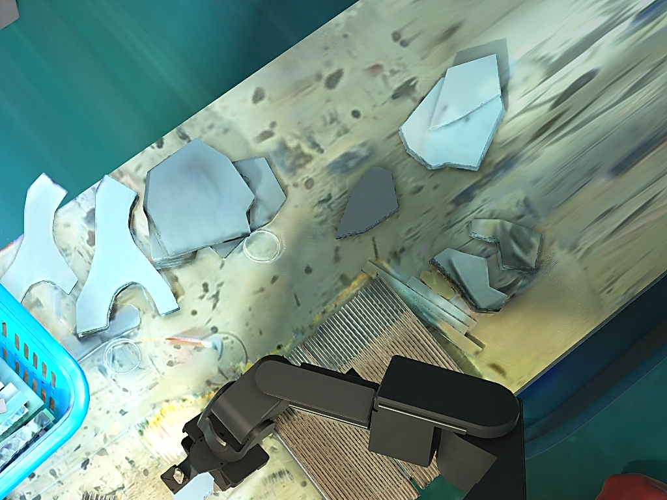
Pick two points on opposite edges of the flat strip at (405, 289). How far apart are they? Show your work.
Physical size ~ 17.2 cm
Endpoints: (367, 261), (465, 333)
Size in pixels = sqrt((465 - 367)**2 + (333 - 261)**2) = 122 px
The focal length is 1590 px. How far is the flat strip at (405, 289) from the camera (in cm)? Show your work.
Distance = focal length * physical size / size in pixels = 1590 * 17.2 / 122 = 224.2 cm
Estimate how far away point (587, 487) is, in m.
3.106
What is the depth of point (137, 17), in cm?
339.6
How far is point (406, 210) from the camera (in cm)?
229.3
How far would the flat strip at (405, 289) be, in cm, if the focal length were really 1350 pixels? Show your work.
Distance = focal length * physical size / size in pixels = 1350 * 17.2 / 122 = 190.3 cm
